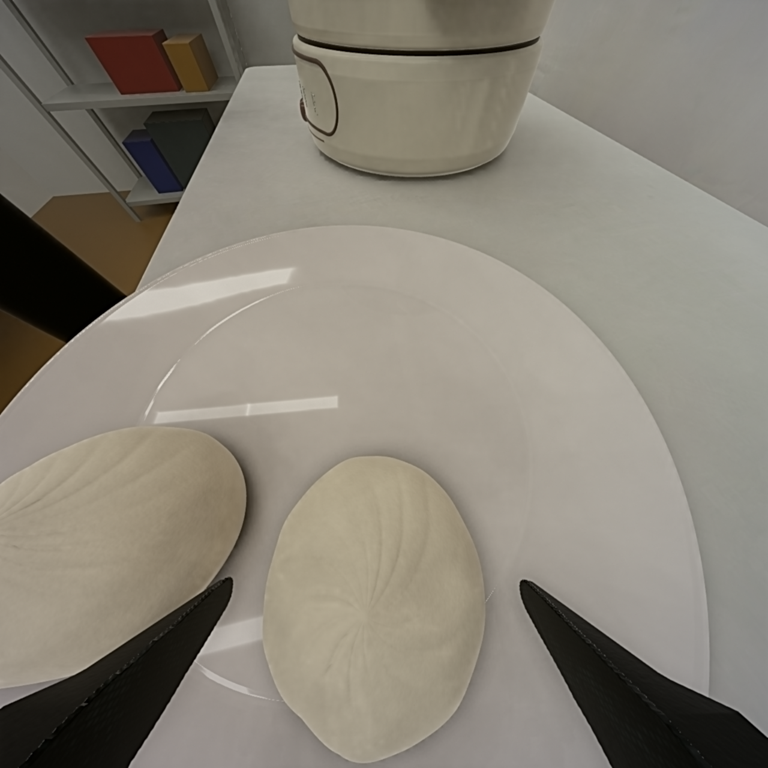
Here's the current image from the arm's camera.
closest to claw, the spot at (x=188, y=689) or the spot at (x=197, y=423) ... The spot at (x=188, y=689).
fingers to the spot at (x=445, y=352) forward along the tool axis ... 67 millimetres.
the spot at (x=445, y=352) L/R of the fingertips ... Right.
